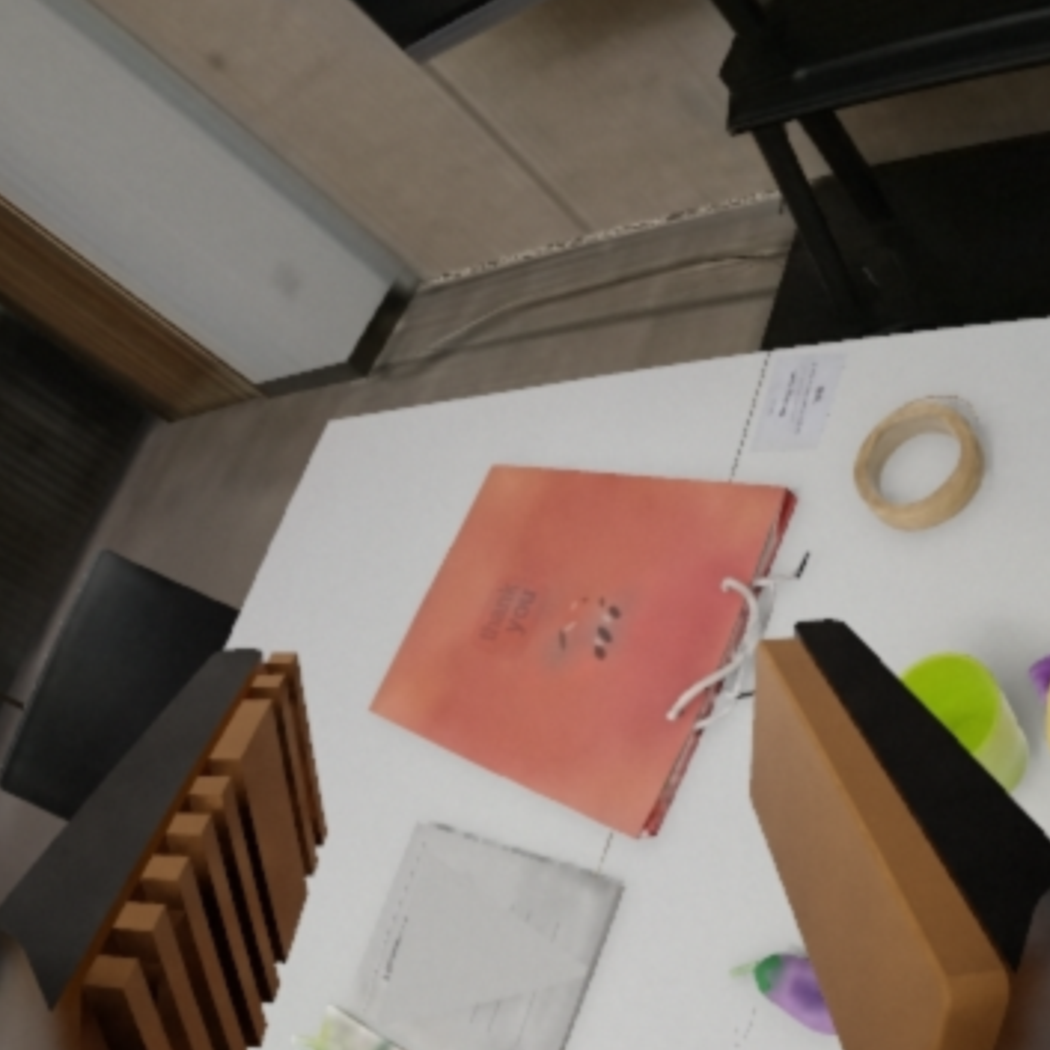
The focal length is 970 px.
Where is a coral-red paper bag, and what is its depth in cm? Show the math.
Position in the image: (611, 572)
Endpoints: (519, 784), (672, 479)
Size in the image = √((672 - 519)² + (784 - 479)²) = 341 px
True size ≈ 29.7 cm
Depth = focal length × true size / size in the image = 970 × 29.7 / 341 = 84.5 cm
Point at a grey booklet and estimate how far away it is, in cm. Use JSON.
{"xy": [507, 959], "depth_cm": 71.4}
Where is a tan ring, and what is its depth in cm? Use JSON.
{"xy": [884, 438], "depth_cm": 71.3}
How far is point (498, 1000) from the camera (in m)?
0.702
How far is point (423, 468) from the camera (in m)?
1.173
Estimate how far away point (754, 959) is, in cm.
59.4
